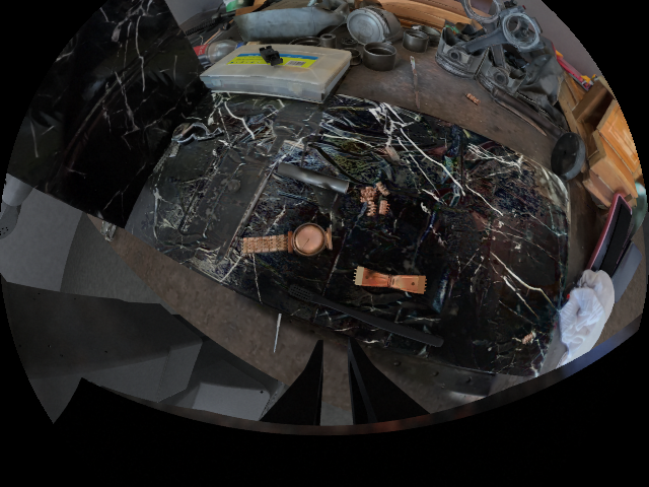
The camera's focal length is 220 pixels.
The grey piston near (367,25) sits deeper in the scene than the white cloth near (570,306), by 5.0 in.
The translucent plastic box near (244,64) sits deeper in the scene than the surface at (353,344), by 7.3 in.
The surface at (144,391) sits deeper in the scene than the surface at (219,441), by 8.5 in.
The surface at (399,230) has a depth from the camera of 10.3 in.
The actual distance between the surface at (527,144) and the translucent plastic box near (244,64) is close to 22.1 in.
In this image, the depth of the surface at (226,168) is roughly 12.0 in.
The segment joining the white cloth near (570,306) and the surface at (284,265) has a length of 17.7 in.
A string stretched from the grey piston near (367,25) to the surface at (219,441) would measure 23.2 in.
